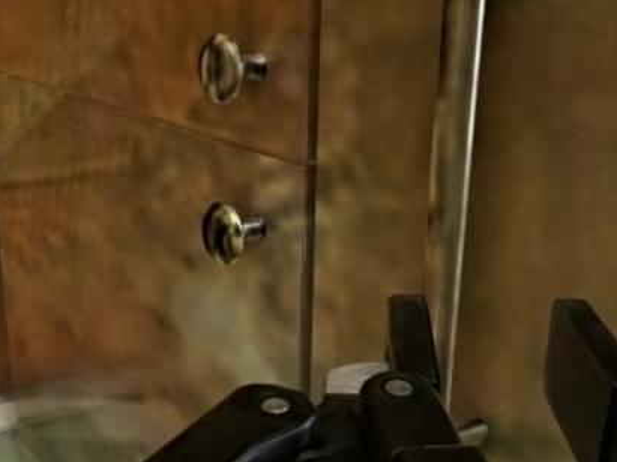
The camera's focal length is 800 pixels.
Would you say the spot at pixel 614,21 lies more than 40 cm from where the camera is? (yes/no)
no
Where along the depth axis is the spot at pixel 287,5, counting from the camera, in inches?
13.7 in
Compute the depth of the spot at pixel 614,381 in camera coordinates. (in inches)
5.0 in
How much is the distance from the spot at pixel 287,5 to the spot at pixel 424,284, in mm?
156 mm
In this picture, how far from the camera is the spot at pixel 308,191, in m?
0.359 m
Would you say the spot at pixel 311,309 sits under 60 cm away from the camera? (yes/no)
yes
